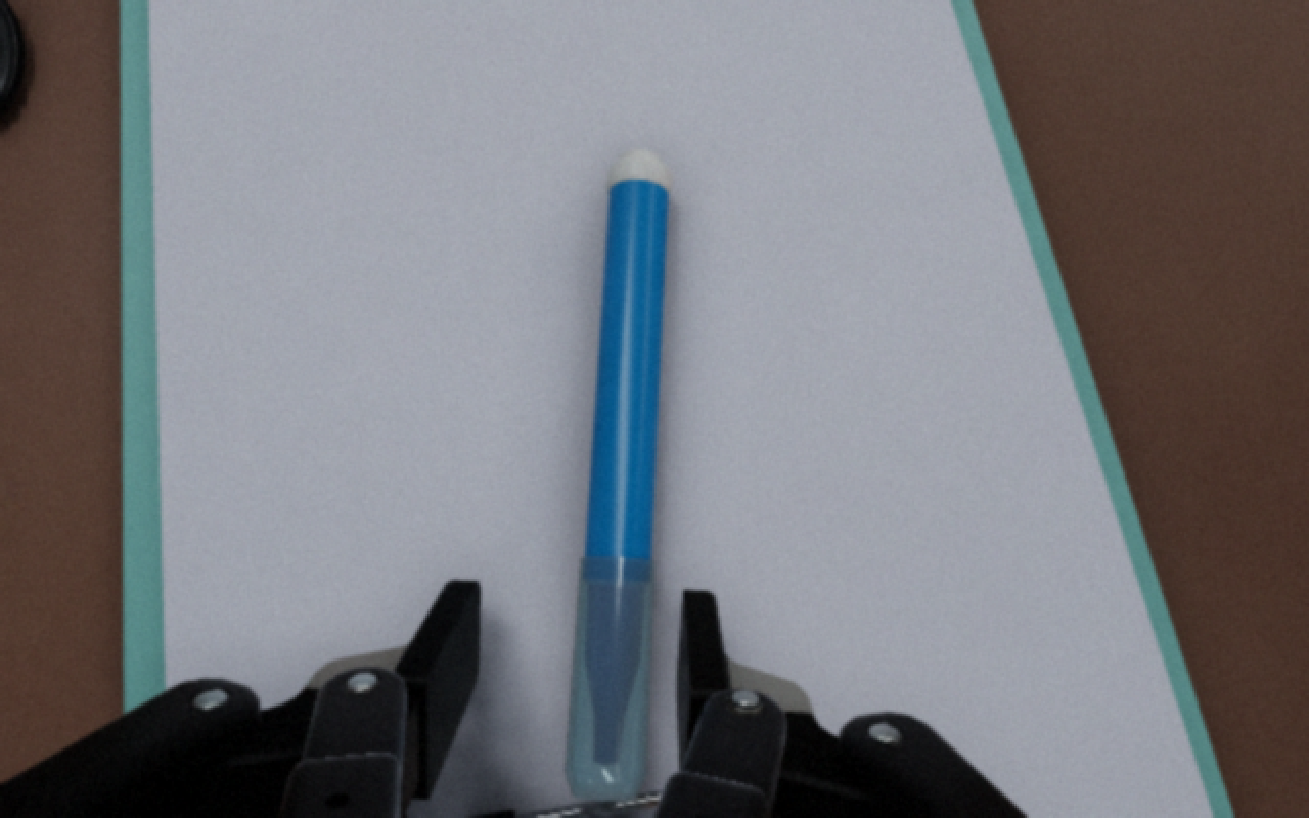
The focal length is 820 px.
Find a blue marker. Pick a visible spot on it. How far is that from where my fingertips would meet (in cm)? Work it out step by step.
Where the fingertips would meet: at (580, 628), depth ≈ 16.4 cm
Blue marker: at (616, 510), depth ≈ 16.8 cm
Ahead = object depth − fingertip depth = 16.8 − 16.4 = 0.4 cm
Right of the fingertips ≈ 0.7 cm
Down from the fingertips ≈ -2.3 cm
Total distance = √(ahead² + right² + down²) = √(0.4² + 0.7² + (-2.3)²) = 2.4 cm
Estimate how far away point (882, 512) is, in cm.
18.5
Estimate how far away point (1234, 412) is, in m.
0.199
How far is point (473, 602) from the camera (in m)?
0.155
